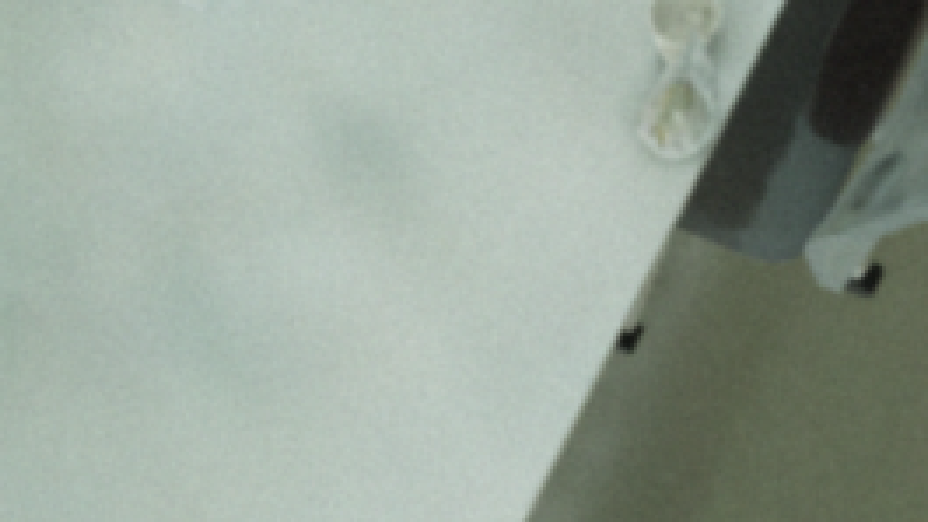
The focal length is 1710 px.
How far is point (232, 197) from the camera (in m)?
1.76
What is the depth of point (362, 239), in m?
1.73
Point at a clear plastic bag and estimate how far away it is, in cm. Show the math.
Pixel: (674, 99)
Edge pixels: (650, 150), (714, 68)
Size in pixels = √((714 - 650)² + (150 - 68)²) = 104 px
True size ≈ 9.7 cm
Distance from the camera = focal length · true size / size in pixels = 1710 · 9.7 / 104 = 159.5 cm
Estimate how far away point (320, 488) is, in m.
1.69
